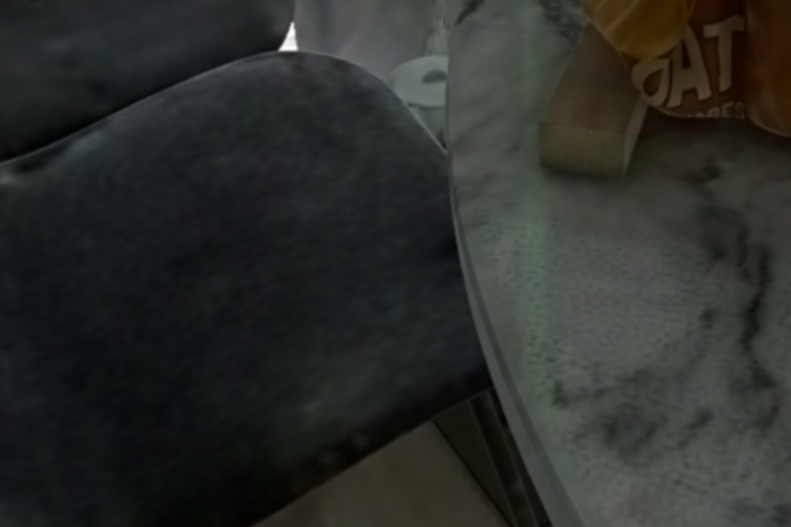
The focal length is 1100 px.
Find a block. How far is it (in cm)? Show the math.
Pixel: (588, 119)
Opposite edges: (554, 90), (642, 122)
Span in the image = sqrt((642 - 554)**2 + (122 - 90)**2) = 94 px
Real span ~ 2.9 cm
Depth = focal length * real span / span in the image = 1100 * 2.9 / 94 = 33.9 cm
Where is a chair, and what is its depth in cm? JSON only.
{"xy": [189, 250], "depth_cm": 80.0}
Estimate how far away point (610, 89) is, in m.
0.323
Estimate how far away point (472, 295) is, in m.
0.289
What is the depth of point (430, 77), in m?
1.411
